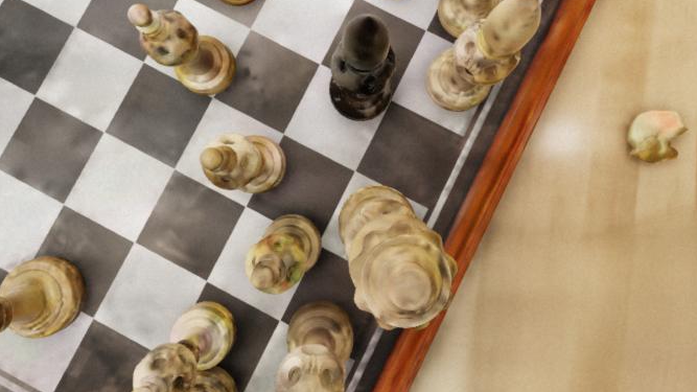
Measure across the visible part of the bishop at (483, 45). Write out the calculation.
True size ≈ 2.3 cm
Edge pixels: (466, 28), (509, 72)
Apparent size = √((509 − 466)² + (72 − 28)²) = 62 px
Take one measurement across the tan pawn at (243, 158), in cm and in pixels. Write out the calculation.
True size ≈ 2.1 cm
Edge pixels: (239, 190), (246, 136)
Apparent size = √((246 − 239)² + (190 − 136)²) = 54 px
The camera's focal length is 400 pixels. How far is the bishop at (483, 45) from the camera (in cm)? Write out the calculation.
Depth = focal length × true size / apparent size = 400 × 2.3 / 62 = 14.8 cm
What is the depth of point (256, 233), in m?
0.193
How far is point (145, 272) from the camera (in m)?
0.191
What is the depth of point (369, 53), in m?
0.118
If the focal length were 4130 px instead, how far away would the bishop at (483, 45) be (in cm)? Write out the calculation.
Depth = focal length × true size / apparent size = 4130 × 2.3 / 62 = 153.2 cm
